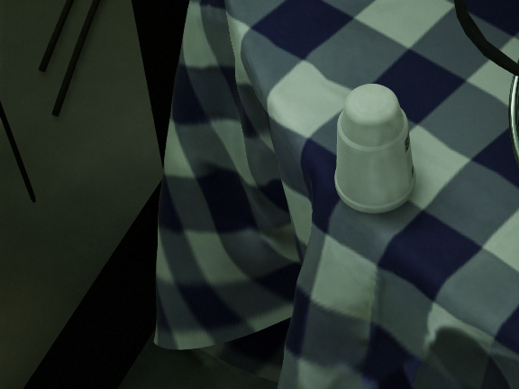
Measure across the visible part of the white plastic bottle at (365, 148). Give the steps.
Real size ≈ 4.0 cm
Endpoints: (336, 148), (410, 148)
Size in pixels = 410 − 336 = 74 px
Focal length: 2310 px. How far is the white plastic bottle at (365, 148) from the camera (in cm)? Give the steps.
Distance = focal length × real size / size in pixels = 2310 × 4.0 / 74 = 124.9 cm
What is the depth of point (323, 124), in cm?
130.5
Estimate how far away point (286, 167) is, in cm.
132.3
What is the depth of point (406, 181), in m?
1.260
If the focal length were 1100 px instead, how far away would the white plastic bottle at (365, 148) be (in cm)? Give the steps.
Distance = focal length × real size / size in pixels = 1100 × 4.0 / 74 = 59.5 cm
